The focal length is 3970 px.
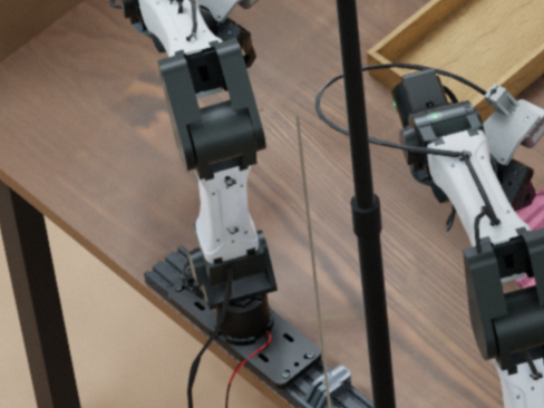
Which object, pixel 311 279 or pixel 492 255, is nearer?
pixel 492 255

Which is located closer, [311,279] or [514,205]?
[514,205]

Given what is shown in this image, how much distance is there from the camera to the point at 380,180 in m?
4.783

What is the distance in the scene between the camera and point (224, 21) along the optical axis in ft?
15.179

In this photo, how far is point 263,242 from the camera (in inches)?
178.83

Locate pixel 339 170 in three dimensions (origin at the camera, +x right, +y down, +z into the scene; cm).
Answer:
(8.2, -4.1, 479.8)

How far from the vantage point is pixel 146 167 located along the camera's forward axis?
482.3cm

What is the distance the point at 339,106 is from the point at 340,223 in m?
0.184

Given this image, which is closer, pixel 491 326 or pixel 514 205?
pixel 491 326

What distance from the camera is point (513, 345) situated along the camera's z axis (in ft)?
13.504

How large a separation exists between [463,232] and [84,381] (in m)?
1.016

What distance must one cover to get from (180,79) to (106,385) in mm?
1354

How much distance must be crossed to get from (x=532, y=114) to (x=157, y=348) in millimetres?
1330

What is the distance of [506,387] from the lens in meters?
4.164

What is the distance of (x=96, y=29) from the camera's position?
16.312 feet

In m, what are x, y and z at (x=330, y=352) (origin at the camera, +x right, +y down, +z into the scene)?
(0.068, 0.173, 4.624)

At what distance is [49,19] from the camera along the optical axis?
4.974 meters
